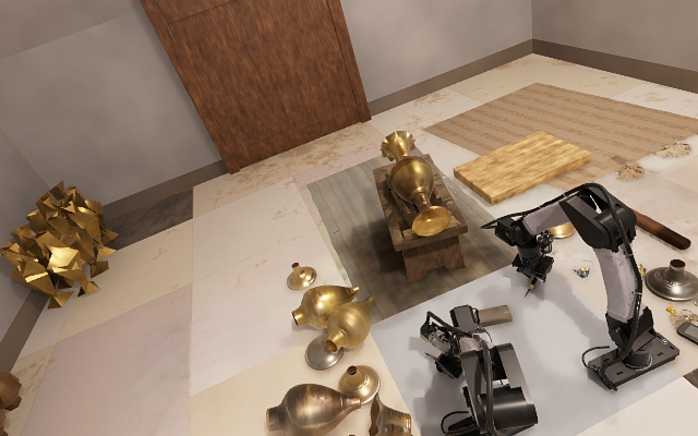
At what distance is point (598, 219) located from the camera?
2.762 ft

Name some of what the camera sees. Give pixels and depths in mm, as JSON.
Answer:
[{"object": "large gold brass vase", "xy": [416, 177], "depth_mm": 1240}]

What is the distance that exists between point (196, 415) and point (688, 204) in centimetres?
172.0

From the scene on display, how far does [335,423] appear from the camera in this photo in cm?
102.4

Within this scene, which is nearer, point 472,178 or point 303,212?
point 472,178

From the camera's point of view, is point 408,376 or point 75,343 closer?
point 408,376

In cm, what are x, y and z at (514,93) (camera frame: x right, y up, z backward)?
(97.1, 73.4, -239.2)

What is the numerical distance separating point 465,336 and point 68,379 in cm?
149.4

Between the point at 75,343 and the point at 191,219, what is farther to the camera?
the point at 191,219

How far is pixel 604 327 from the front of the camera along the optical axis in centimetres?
109.3

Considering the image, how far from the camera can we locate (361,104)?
261.5cm

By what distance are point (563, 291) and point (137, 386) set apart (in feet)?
4.670

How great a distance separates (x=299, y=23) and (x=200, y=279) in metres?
1.511

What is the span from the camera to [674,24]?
1.831 metres

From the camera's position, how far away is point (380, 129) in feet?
8.300

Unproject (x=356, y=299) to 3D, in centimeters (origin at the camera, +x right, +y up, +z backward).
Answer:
(2.5, -28.6, -143.4)

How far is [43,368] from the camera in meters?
1.611

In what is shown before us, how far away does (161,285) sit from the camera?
1.843 metres
